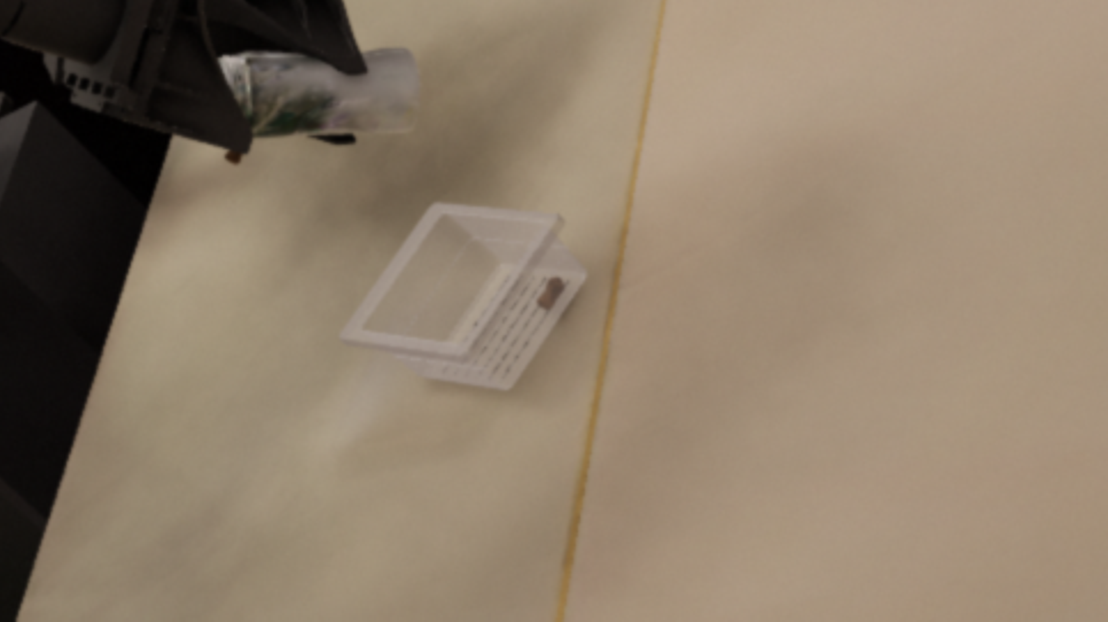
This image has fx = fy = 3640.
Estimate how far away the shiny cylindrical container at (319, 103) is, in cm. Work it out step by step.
True size ≈ 4.4 cm
Edges: (318, 60), (320, 135)
Apparent size = sqrt((320 - 318)^2 + (135 - 60)^2) = 75 px
Distance from the camera = focal length * true size / apparent size = 3640 * 4.4 / 75 = 213.5 cm
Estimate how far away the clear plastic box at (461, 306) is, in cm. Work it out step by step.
True size ≈ 10.9 cm
Edges: (416, 373), (527, 211)
Apparent size = sqrt((527 - 416)^2 + (373 - 211)^2) = 196 px
Distance from the camera = focal length * true size / apparent size = 3640 * 10.9 / 196 = 202.4 cm
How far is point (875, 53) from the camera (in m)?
1.96
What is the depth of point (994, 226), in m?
1.78
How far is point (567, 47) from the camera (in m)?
2.16
